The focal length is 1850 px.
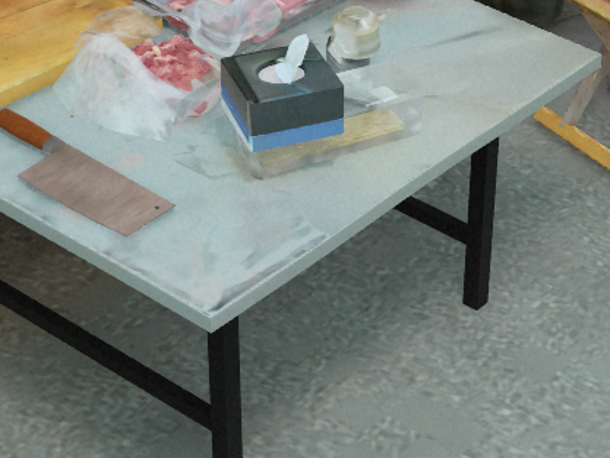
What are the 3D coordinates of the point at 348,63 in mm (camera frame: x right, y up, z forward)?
(58, 220, 2455)

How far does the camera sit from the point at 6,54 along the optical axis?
8.356 ft

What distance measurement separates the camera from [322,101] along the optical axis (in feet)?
7.45

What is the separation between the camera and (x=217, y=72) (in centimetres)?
248.2

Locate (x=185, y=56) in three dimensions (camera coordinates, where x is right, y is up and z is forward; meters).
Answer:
(-0.160, 0.232, 2.500)

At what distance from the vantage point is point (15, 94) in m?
2.49

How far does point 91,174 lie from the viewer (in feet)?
7.69

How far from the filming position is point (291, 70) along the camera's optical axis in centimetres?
229.6

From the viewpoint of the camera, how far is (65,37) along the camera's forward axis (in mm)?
2586

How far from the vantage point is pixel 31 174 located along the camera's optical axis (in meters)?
2.35

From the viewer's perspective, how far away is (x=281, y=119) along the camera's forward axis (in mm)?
2262

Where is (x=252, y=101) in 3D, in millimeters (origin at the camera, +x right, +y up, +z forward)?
(-63, 153, 2236)
